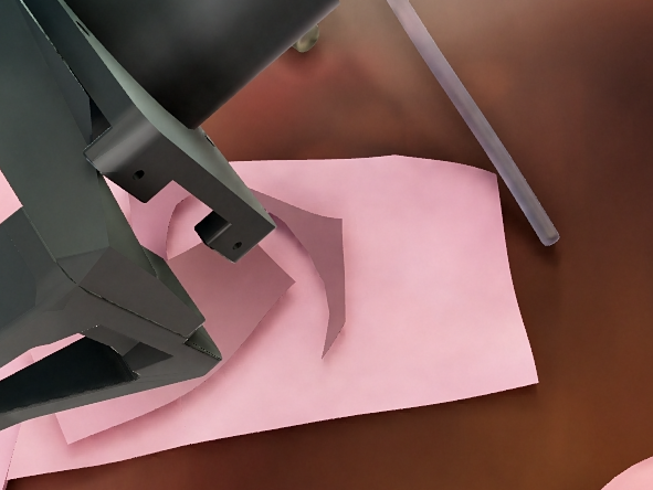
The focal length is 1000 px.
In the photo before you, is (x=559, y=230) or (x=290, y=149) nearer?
(x=559, y=230)

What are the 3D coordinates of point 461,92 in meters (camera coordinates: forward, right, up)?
(0.376, 0.051, 0.057)

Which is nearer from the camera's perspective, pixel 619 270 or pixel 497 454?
pixel 497 454

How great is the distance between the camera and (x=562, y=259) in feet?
1.207

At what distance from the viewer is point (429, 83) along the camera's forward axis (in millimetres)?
412

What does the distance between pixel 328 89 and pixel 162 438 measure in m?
0.158

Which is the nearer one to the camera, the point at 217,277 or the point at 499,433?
the point at 499,433

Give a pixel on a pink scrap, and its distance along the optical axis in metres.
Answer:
(328,236), 0.375 metres

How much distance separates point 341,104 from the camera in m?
0.410

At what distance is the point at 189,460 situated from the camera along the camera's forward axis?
344 mm

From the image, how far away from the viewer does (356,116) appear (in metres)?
0.407

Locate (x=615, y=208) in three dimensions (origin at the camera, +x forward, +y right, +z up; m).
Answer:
(0.376, 0.109, 0.014)

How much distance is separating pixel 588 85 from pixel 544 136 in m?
0.031

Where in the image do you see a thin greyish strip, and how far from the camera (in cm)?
(407, 21), 38.3 cm

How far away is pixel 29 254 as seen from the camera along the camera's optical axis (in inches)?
6.98

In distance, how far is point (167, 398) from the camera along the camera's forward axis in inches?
13.74

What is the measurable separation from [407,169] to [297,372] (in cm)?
9.3

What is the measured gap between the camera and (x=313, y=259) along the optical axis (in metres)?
0.371

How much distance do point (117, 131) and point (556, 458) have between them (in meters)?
0.211
